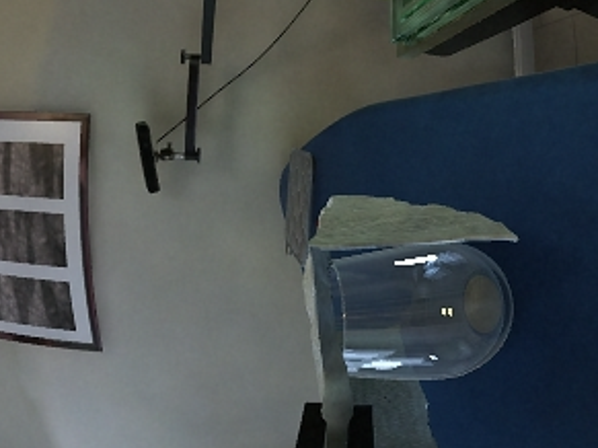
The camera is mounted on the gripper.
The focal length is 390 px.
depth from camera for the spot at pixel (x=109, y=27)
around 0.867 m
Can you tell how far the spot at pixel (x=157, y=294) is from the camera?
around 1.009 m
Determine whether the spot at pixel (x=475, y=206) is located at a distance greater than 0.4 m from the camera.
no
